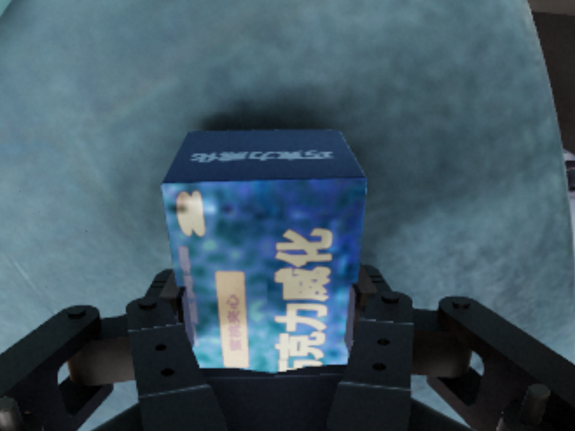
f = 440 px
Work out how far pixel 44,86 is from the camera's viewpoint. No need to be exact. Say it as you would aloud.
Answer: Fifteen centimetres
Compute the depth difference, pixel 95,227 minus pixel 27,414. No need to be exact. Say it as you would aloud.
Answer: Ten centimetres
Let me know whether pixel 100,123 is farther from the camera than 8.3 centimetres. Return a boolean.
Answer: True
In this photo, does pixel 25,34 lie less than 30 centimetres from the point the shot was taken from? Return a boolean.
Answer: True
Depth reading at pixel 292,243? No need to be exact. Say it as you would aloud.
Answer: Twelve centimetres
9 centimetres: is pixel 205,281 farther than that from the camera? Return a boolean.
Answer: True
